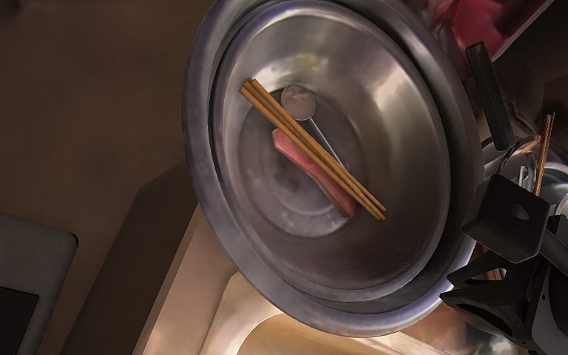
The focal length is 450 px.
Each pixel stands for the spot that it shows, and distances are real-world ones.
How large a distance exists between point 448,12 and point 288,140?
36.5cm

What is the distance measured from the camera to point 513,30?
0.668 meters

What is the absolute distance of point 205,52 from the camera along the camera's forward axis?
14.09 inches

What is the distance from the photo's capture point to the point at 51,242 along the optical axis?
3.017 ft

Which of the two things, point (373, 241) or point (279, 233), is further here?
point (373, 241)

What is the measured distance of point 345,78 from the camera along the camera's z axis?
1.780ft

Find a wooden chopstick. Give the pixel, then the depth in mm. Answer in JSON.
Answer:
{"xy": [264, 92], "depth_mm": 449}

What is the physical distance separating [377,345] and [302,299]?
23.4cm

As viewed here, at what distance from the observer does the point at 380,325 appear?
0.397m

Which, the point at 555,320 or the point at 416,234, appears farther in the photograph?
the point at 416,234

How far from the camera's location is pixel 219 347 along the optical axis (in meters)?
0.437

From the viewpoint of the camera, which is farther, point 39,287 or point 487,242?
point 39,287

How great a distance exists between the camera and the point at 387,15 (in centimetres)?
50.7

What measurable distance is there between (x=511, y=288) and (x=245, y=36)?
0.296m

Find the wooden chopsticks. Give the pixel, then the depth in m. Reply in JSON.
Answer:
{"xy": [543, 140], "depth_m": 0.561}

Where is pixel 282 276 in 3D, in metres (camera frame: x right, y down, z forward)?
(-0.001, 0.082, 0.376)

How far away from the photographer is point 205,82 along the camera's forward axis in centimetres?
35.2

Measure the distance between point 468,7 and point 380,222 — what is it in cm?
36.4

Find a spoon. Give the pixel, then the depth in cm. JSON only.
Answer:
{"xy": [300, 96], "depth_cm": 52.6}

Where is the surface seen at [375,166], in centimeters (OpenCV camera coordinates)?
(11.2, -1.4, 55.8)
